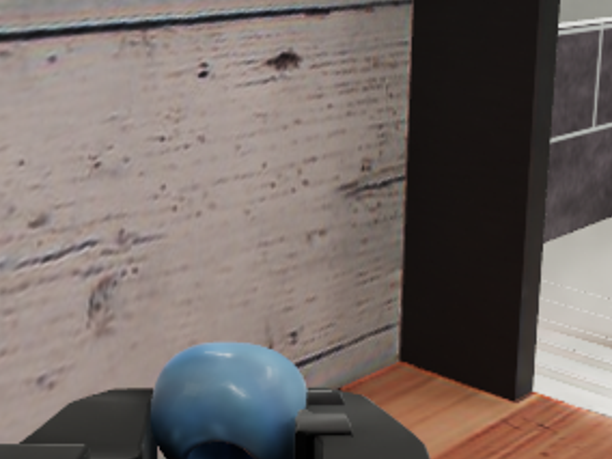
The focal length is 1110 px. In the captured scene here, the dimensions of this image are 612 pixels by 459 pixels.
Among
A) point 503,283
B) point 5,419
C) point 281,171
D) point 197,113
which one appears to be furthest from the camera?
point 503,283

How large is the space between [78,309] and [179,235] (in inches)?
1.37

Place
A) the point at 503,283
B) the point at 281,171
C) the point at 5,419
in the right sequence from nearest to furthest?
the point at 5,419
the point at 281,171
the point at 503,283

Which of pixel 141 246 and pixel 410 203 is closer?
pixel 141 246

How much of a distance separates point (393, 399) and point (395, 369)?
23 mm

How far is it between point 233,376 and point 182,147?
136 millimetres

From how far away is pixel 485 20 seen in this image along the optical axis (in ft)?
1.079

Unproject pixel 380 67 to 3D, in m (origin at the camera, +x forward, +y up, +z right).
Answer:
(0.341, 0.050, 0.023)

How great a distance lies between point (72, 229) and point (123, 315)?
30mm

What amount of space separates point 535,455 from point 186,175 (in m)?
0.126

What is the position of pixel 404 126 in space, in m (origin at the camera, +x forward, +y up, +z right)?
(0.355, 0.033, 0.031)

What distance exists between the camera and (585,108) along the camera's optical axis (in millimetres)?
517

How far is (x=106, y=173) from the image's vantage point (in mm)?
272

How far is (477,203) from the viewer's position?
345 millimetres

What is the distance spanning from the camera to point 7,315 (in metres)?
0.260

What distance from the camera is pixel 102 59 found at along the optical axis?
10.39 inches

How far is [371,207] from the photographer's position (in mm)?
352

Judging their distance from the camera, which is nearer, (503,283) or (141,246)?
(141,246)

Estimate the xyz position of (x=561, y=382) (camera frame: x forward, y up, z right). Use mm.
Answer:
(366, -50, 83)

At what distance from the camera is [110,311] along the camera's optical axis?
283 mm

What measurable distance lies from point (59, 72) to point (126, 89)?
0.066 feet

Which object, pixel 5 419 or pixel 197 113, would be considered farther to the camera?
pixel 197 113

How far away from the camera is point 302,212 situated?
1.077ft
